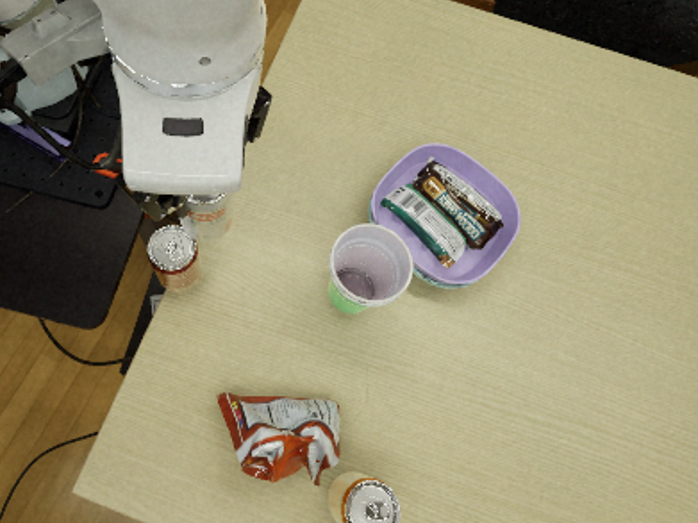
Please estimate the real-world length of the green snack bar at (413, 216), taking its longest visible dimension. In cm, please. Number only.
12.5
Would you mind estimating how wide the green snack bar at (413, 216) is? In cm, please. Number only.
4.6
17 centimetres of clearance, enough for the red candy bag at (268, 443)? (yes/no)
Yes
